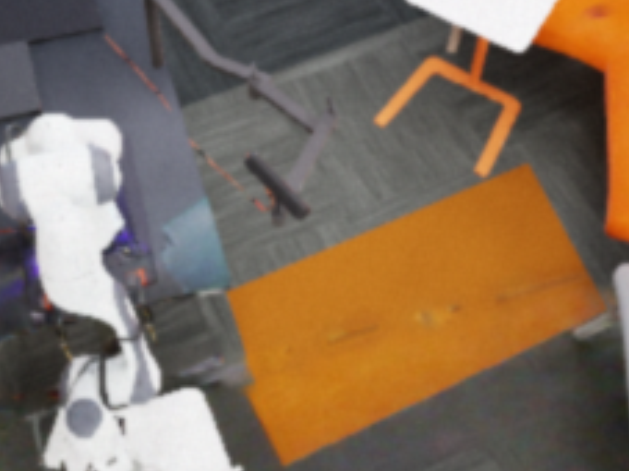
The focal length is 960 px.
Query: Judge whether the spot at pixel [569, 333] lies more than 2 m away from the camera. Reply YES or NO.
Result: YES
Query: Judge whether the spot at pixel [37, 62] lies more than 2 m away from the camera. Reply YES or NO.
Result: YES
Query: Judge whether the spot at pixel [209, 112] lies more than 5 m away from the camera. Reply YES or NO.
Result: NO
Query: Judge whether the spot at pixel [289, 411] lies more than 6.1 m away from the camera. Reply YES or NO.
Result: NO
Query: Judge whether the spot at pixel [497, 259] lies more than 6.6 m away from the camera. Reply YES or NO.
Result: NO
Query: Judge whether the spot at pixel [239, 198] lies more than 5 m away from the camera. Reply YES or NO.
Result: NO
